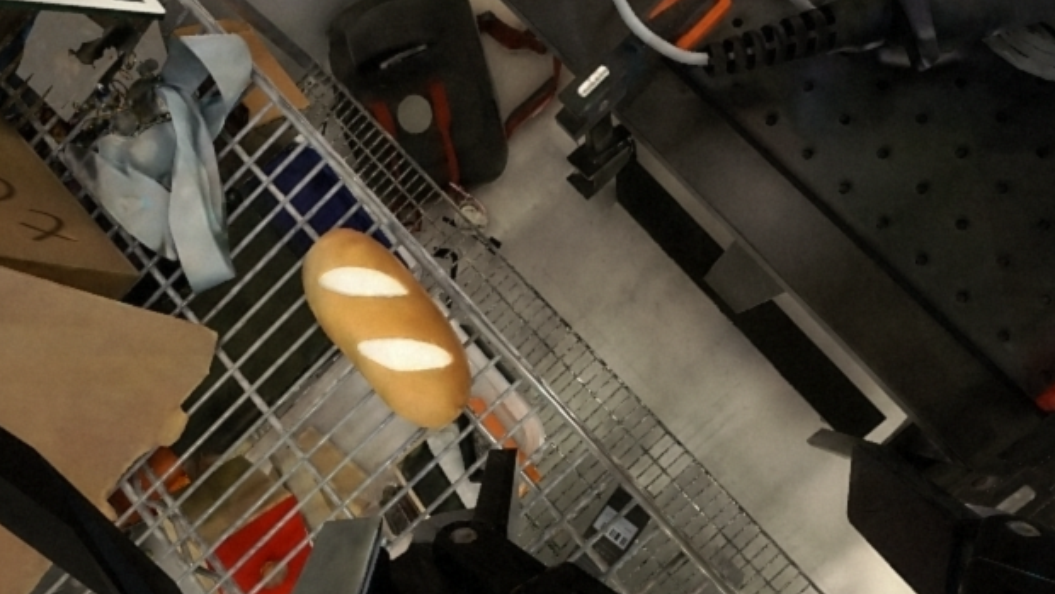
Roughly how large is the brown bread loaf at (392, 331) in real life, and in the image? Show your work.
True span ≈ 13.3 cm
Opposite edges: (315, 241), (460, 411)
Apparent span = √((460 − 315)² + (411 − 241)²) = 223 px
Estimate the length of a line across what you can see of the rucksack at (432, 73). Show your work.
True span ≈ 39.5 cm
Opposite edges: (345, 5), (511, 136)
Apparent span = √((511 − 345)² + (136 − 5)²) = 211 px
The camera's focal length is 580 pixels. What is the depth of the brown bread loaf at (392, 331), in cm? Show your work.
Depth = focal length × true span / apparent span = 580 × 13.3 / 223 = 34.6 cm
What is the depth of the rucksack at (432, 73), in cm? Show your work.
Depth = focal length × true span / apparent span = 580 × 39.5 / 211 = 108.6 cm
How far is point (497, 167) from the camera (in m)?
1.066
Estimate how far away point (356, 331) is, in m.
0.328
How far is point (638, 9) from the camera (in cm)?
33.1
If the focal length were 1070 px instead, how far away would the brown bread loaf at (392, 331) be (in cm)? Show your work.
Depth = focal length × true span / apparent span = 1070 × 13.3 / 223 = 63.8 cm
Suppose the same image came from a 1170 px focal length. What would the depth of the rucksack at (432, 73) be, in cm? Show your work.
Depth = focal length × true span / apparent span = 1170 × 39.5 / 211 = 219.0 cm
